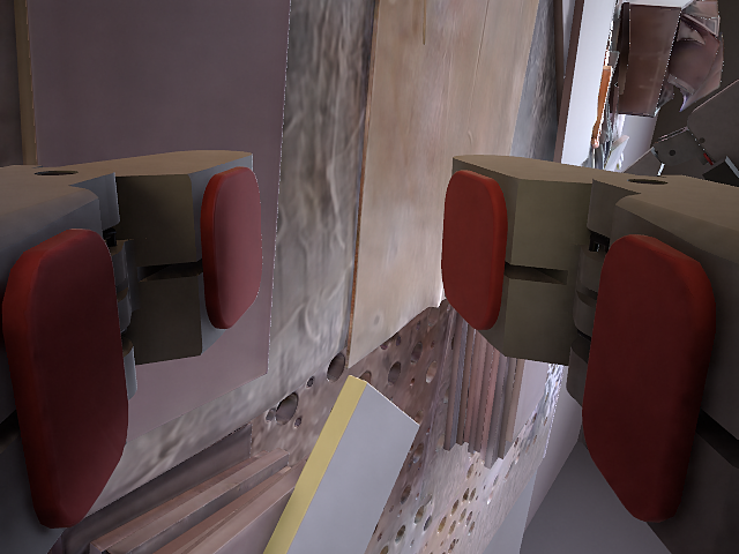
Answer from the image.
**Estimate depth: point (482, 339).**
~727 mm

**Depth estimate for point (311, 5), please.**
~298 mm

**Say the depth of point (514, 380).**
~727 mm

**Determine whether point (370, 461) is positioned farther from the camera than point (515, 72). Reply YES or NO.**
NO

